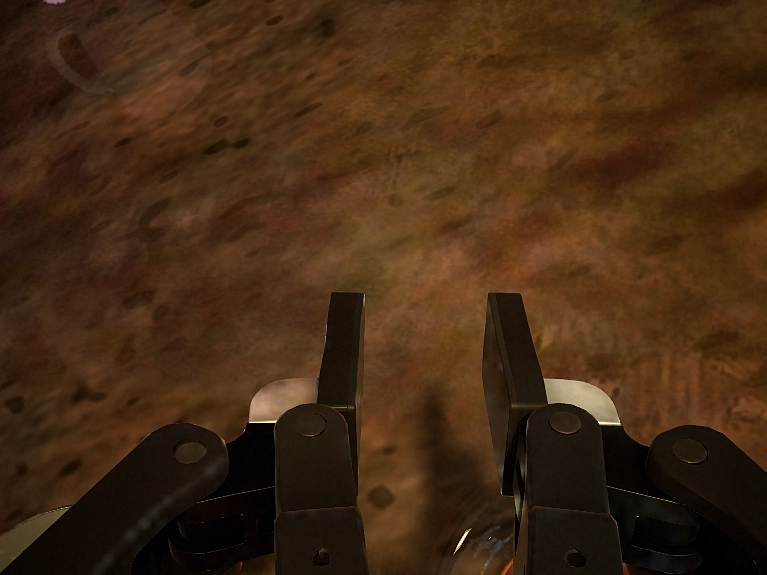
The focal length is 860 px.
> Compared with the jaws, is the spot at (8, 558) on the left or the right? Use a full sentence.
The spot at (8, 558) is positioned to the gripper's left.
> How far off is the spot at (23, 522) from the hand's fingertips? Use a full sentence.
From the end effector fingertips to the spot at (23, 522) it is 165mm.
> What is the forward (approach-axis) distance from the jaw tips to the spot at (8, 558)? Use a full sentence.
Measured along the approach axis, the fingertips are short of the spot at (8, 558) by 40mm.
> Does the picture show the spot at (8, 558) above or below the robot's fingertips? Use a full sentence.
In the picture, the spot at (8, 558) is below the robot's fingertips.
